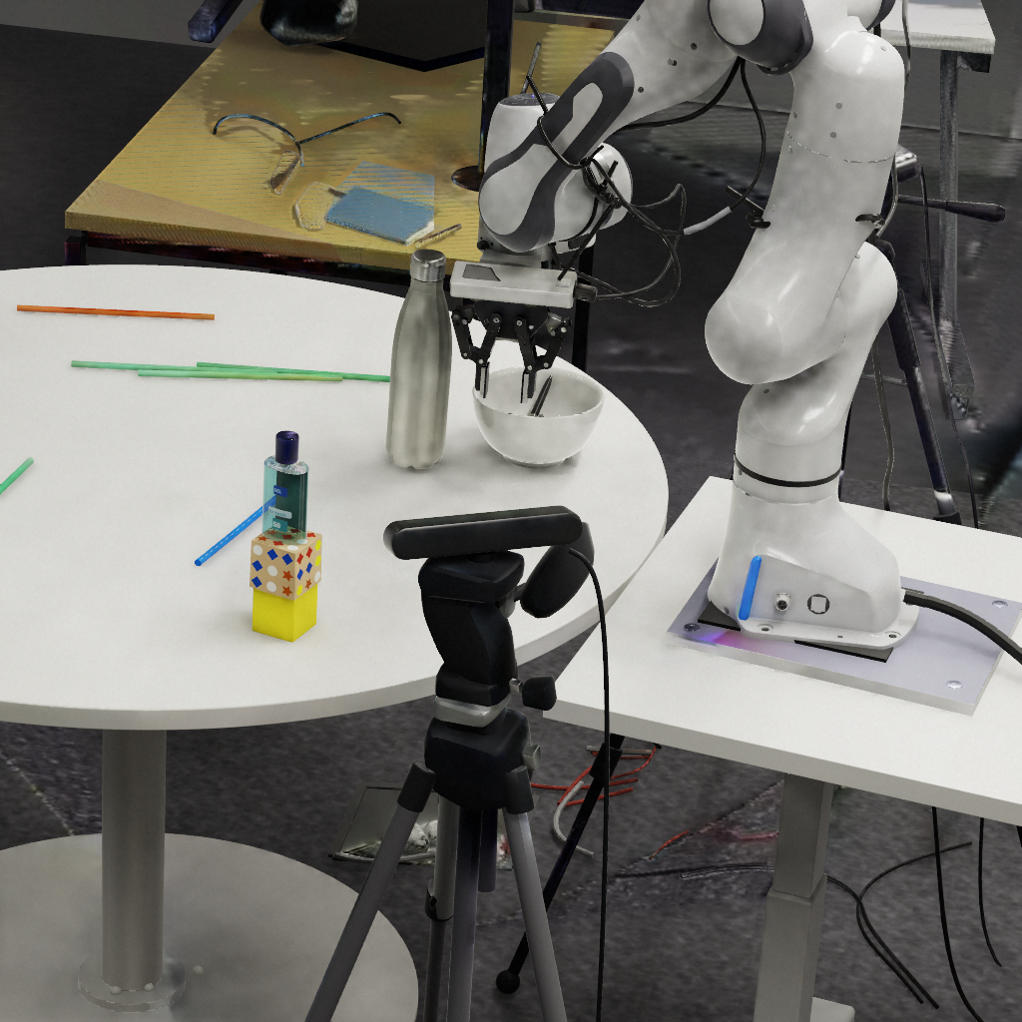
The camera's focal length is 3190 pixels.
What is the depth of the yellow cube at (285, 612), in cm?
334.0
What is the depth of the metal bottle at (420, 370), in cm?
379.0
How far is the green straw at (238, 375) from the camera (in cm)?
384.4
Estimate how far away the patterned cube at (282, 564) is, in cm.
332.5
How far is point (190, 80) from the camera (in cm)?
490.6
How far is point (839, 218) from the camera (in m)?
3.136
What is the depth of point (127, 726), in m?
3.128
